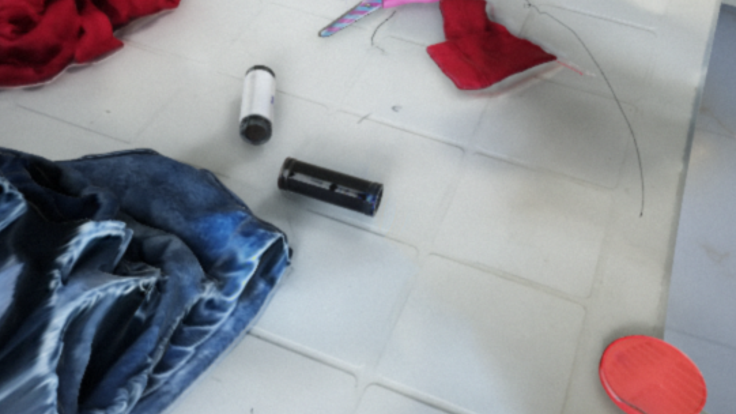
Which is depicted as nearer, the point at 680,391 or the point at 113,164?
the point at 680,391

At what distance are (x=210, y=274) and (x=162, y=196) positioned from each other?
4.6cm

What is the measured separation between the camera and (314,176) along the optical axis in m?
0.454

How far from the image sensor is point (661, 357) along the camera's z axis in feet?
1.320

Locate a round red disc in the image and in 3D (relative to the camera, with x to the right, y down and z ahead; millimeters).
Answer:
(671, 398), at (142, 90, 385)

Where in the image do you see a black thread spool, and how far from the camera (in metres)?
(319,187), 0.453 metres

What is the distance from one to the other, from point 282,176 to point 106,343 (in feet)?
0.508

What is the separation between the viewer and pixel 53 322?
311mm

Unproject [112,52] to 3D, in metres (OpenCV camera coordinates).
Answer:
(-0.174, -0.105, 0.549)

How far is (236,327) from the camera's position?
0.390 m

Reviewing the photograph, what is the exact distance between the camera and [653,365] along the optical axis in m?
0.398

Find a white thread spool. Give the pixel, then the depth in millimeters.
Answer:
[263,108], 492 millimeters

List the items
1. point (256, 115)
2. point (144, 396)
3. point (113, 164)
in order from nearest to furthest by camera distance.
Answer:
point (144, 396) < point (113, 164) < point (256, 115)

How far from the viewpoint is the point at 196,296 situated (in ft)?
1.259

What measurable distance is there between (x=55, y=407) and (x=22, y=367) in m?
0.022

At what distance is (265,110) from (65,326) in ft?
0.705

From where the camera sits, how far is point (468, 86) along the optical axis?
54.8cm

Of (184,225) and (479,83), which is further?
(479,83)

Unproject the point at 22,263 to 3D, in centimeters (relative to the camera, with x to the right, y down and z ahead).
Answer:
(-13.6, 2.2, 31.7)

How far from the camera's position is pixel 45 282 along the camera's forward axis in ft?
1.041
